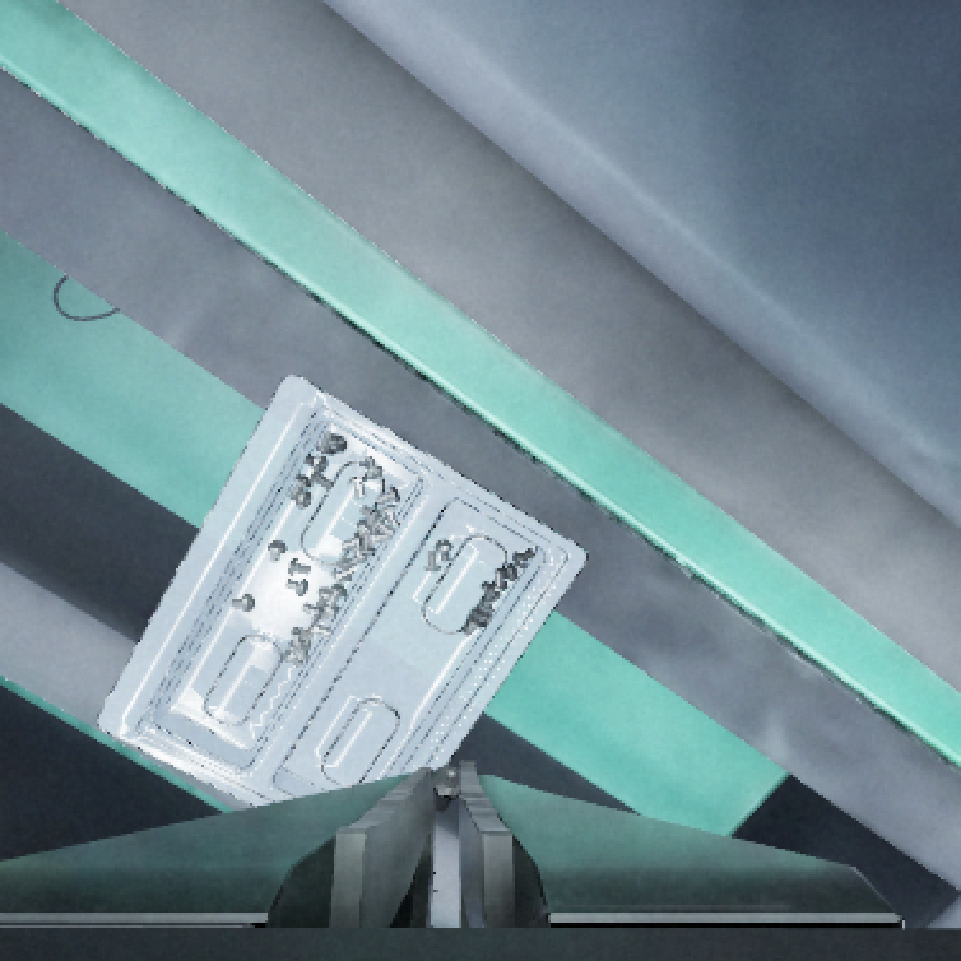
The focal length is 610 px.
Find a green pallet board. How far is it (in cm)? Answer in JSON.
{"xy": [893, 686], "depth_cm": 23.3}
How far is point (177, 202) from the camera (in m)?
0.189
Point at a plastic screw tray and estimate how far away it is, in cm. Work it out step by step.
Pixel: (375, 676)
Endpoints: (191, 547), (477, 718)
Size in the image = sqrt((477 - 191)^2 + (718 - 547)^2) = 333 px
Actual size: about 11.3 cm
Distance from the camera = focal length * actual size / size in the image = 610 * 11.3 / 333 = 20.7 cm
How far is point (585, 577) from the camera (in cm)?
21.9
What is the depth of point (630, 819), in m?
0.055
